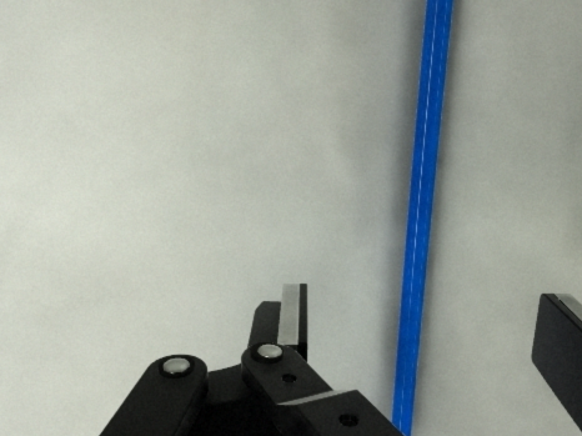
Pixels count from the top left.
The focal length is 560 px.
What's the depth to the blue straw located at column 435, row 74?
A: 18.1 centimeters
B: 11.7 centimeters
A: 18.1 centimeters
I'd like the distance from the camera to pixel column 427, row 410.
A: 15.8 centimeters
B: 7.9 centimeters
C: 22.4 centimeters
D: 11.2 centimeters
C: 22.4 centimeters
10 centimeters: is pixel column 272, row 274 farther than that from the camera?
A: No
B: Yes
B: Yes
